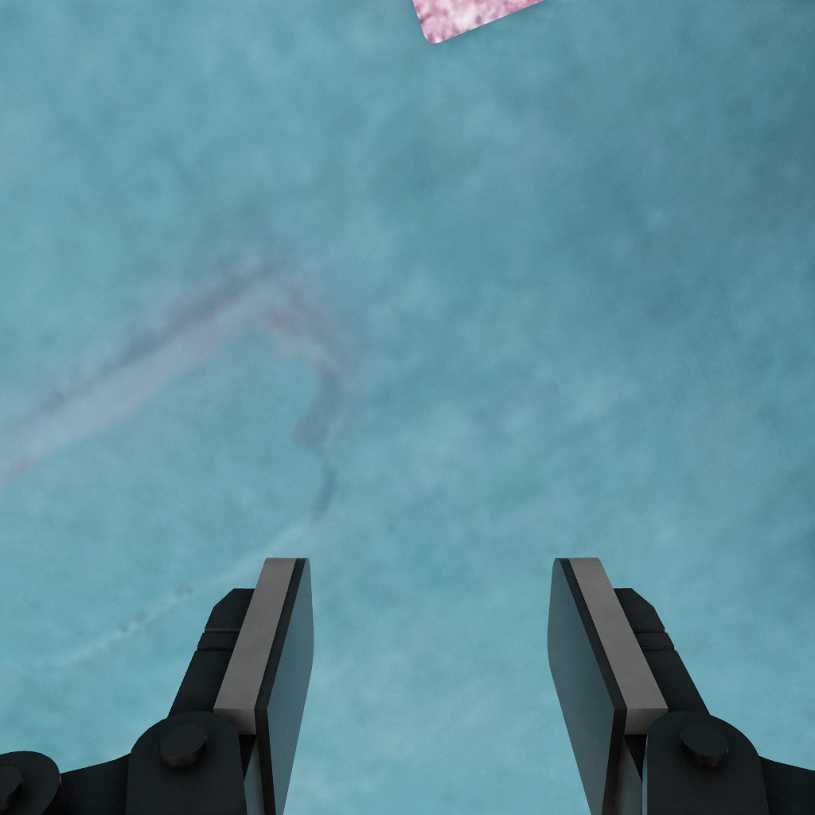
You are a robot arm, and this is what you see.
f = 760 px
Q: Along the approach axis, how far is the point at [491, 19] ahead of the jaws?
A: roughly 14.4 centimeters
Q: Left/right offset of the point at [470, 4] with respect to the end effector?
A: 1.4 centimeters to the right
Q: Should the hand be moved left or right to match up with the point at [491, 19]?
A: right
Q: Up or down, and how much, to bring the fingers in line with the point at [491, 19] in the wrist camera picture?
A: 10.4 centimeters up
